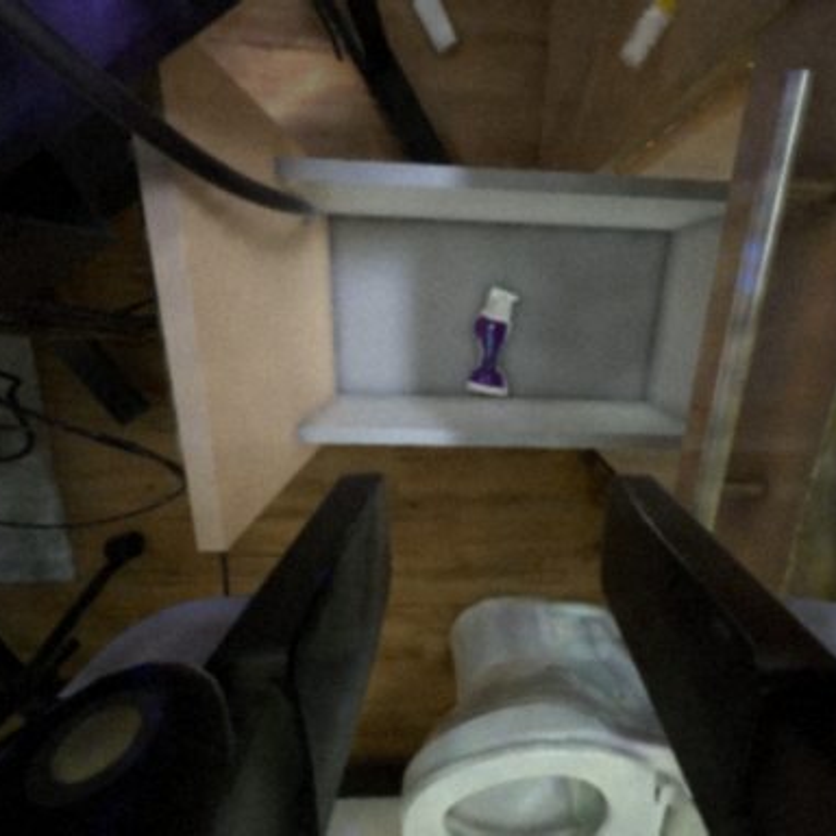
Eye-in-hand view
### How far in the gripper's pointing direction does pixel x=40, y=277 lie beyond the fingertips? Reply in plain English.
About 0.195 m, forward only.

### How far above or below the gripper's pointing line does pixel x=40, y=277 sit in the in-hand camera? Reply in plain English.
Nudge it 0.047 m up.

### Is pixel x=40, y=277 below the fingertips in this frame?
No.

